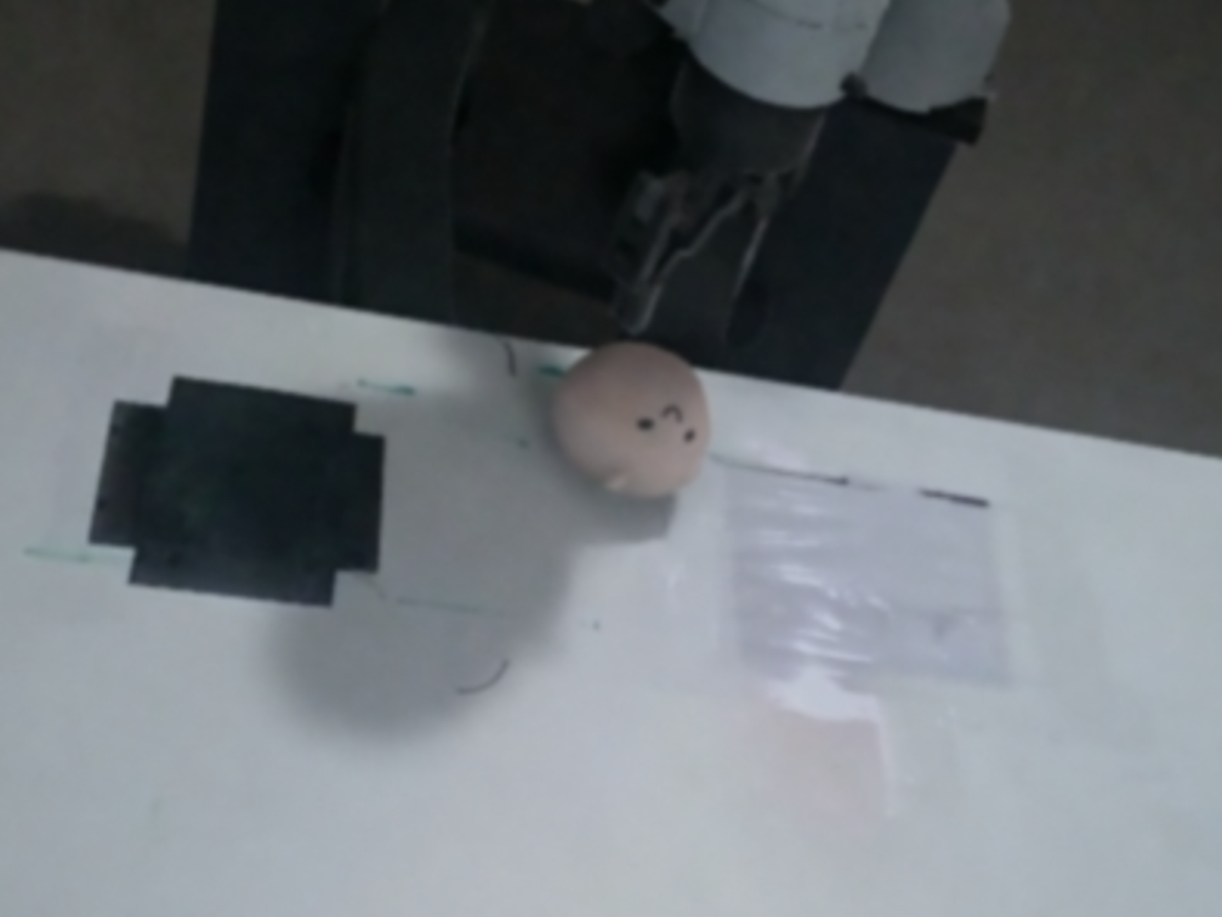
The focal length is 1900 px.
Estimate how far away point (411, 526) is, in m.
1.069
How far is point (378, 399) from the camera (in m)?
1.123
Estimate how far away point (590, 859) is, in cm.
96.6
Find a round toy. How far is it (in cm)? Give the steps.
Location: (631, 436)
Opposite edges: (552, 419), (709, 419)
Span in pixels = 709 − 552 = 157 px
Actual span ≈ 9.1 cm
Distance = focal length × actual span / span in pixels = 1900 × 9.1 / 157 = 110.1 cm
